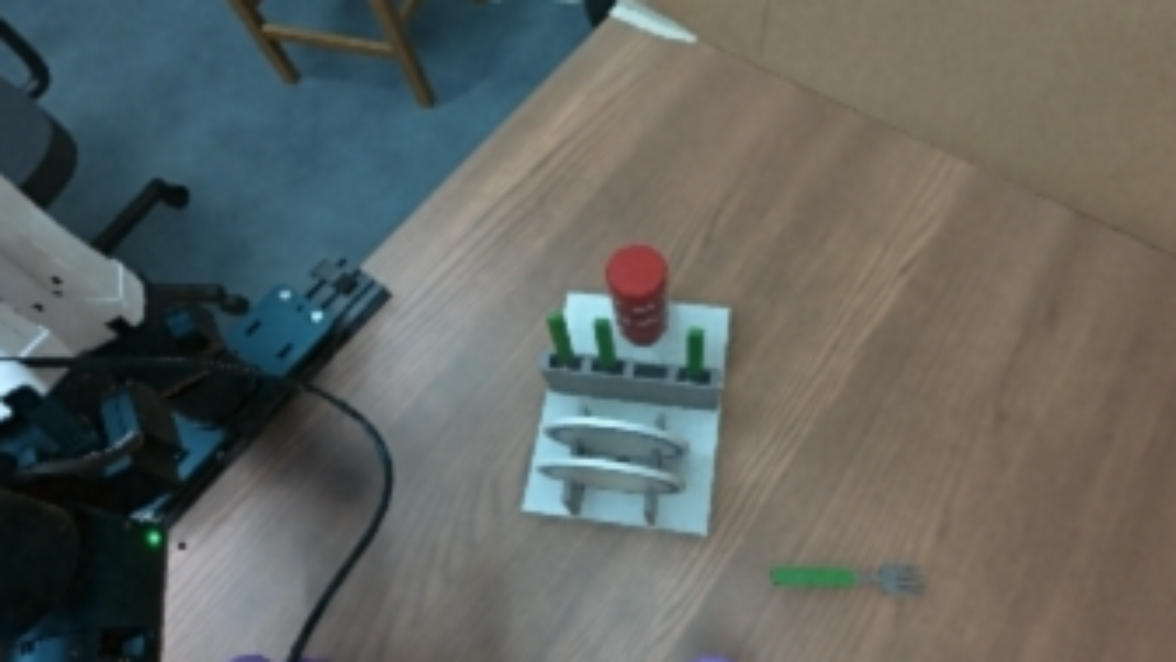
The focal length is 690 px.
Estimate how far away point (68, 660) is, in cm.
26.9
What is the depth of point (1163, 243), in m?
0.629
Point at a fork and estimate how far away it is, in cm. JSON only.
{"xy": [785, 579], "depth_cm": 52.1}
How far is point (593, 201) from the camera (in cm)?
68.7
